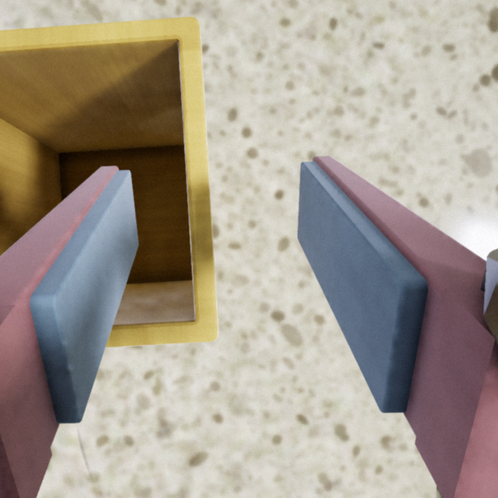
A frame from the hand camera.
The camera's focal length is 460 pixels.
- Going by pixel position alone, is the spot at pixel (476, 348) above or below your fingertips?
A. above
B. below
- B. below
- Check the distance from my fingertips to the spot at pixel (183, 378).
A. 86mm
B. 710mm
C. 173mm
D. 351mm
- C. 173mm
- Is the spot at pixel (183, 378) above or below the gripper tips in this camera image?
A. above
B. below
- B. below
